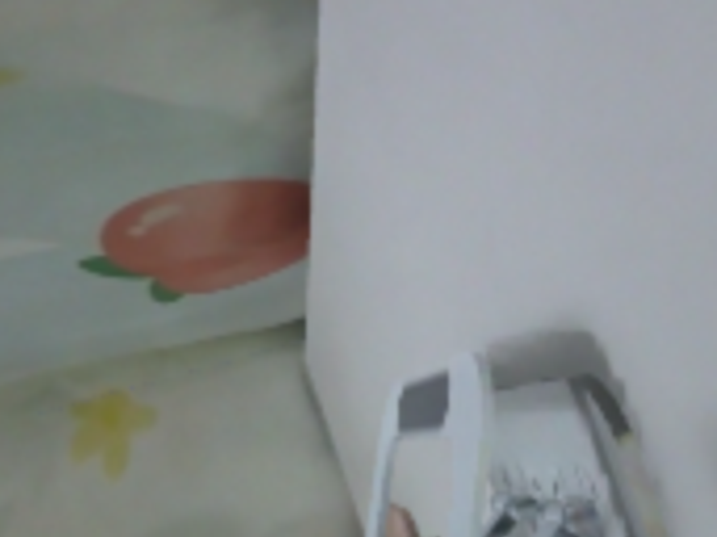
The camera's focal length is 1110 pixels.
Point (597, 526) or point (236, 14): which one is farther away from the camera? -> Point (236, 14).
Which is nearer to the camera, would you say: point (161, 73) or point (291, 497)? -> Point (161, 73).
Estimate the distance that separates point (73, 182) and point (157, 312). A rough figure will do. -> 20 cm.
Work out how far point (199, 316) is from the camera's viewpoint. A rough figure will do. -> 91 cm.
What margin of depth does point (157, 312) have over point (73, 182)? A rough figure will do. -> 17 cm.
